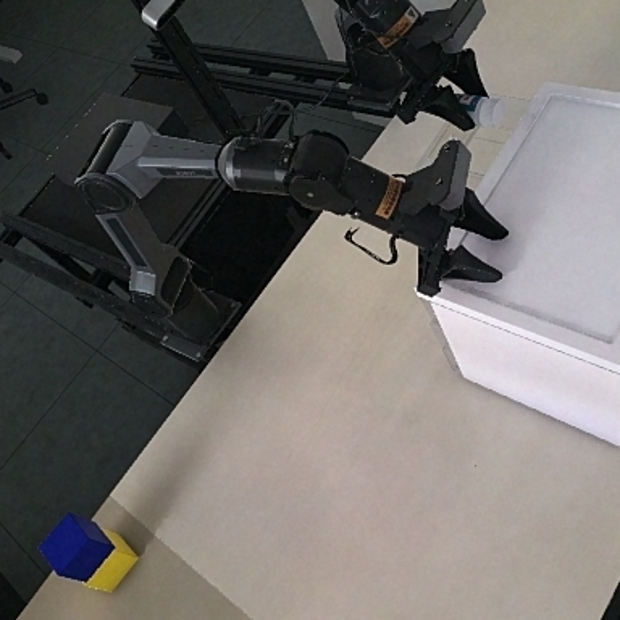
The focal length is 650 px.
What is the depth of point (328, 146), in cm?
65.9
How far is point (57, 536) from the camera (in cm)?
89.1
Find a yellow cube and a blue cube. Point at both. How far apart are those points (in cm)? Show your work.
Yellow cube: pixel (105, 573), depth ≈ 92.8 cm
Blue cube: pixel (65, 544), depth ≈ 88.0 cm
Difference in the image plane ≈ 7.0 cm
Depth difference = 92.8 − 88.0 = 4.8 cm
Distance = √(difference in the image plane² + depth difference²) = √(7.0² + 4.8²) = 8.5 cm
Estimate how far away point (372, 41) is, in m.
1.166
